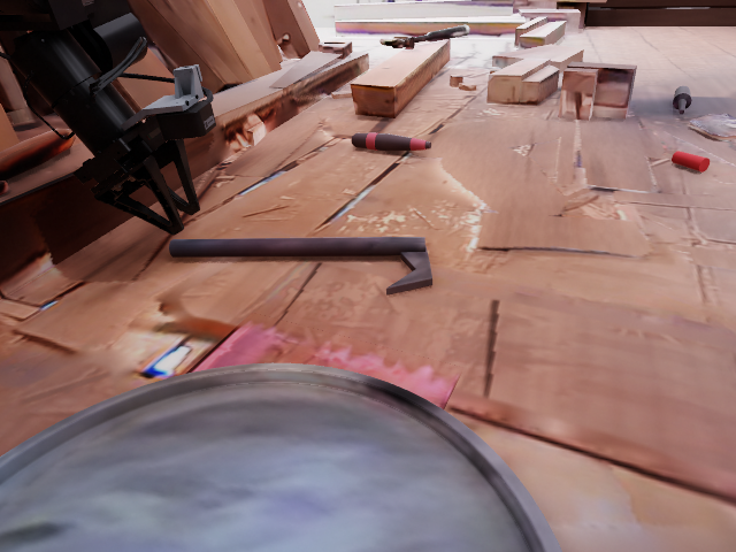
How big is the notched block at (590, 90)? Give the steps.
Actual span ≈ 12.4 cm
Edge pixels: (561, 89), (632, 93)
Span in the image = √((632 − 561)² + (93 − 89)²) = 71 px
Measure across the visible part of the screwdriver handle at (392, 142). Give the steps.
Actual span ≈ 13.5 cm
Edge pixels: (351, 142), (431, 142)
Span in the image = 431 − 351 = 80 px
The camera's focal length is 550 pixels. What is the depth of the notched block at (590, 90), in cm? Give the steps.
Depth = focal length × actual span ÷ span in the image = 550 × 12.4 ÷ 71 = 96.1 cm
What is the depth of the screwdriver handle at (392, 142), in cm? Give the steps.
Depth = focal length × actual span ÷ span in the image = 550 × 13.5 ÷ 80 = 92.8 cm
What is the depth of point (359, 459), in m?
0.334
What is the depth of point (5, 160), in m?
0.572
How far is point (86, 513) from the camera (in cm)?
30.6
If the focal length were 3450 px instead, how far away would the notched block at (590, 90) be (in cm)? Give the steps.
Depth = focal length × actual span ÷ span in the image = 3450 × 12.4 ÷ 71 = 602.5 cm
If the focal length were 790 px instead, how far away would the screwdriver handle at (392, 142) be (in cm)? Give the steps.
Depth = focal length × actual span ÷ span in the image = 790 × 13.5 ÷ 80 = 133.3 cm
